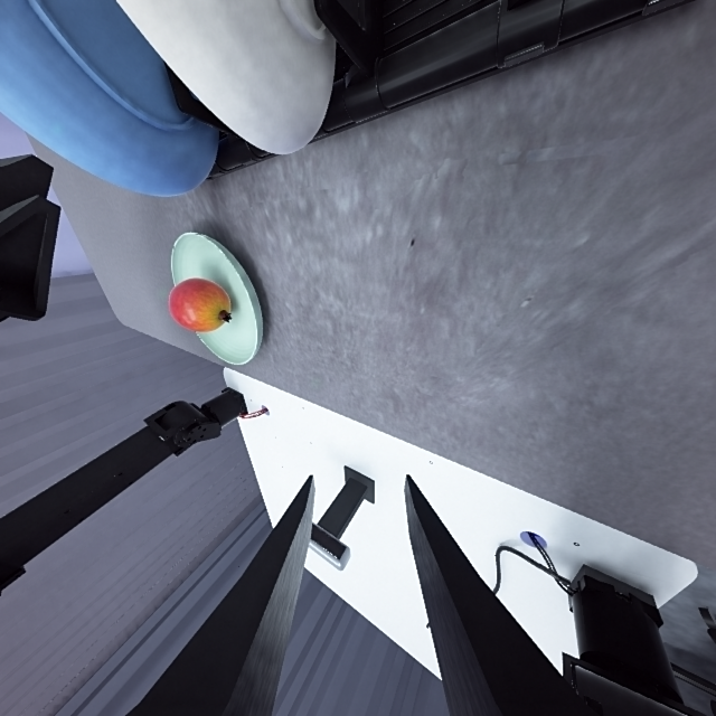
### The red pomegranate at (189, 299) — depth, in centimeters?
33.4 cm

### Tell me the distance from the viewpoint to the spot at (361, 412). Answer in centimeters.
35.1 cm

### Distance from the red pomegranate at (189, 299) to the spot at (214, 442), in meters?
1.688 m

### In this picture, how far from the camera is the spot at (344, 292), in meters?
0.284 m

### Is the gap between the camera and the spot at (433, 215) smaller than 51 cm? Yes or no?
Yes

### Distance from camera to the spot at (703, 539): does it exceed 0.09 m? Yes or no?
Yes

